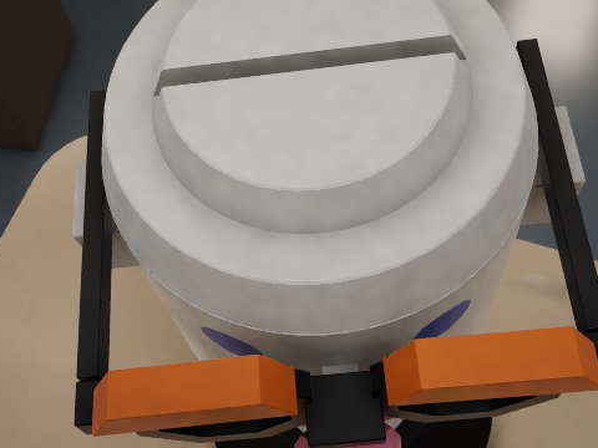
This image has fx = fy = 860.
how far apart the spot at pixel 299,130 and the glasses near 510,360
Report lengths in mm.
47 millimeters.
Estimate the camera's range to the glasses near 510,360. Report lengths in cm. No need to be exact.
13 centimeters.
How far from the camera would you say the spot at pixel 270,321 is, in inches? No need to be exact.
5 inches.
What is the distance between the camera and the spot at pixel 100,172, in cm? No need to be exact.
17 centimeters.
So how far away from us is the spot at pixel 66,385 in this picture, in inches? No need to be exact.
13 inches.
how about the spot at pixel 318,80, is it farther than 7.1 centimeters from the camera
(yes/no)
Yes.
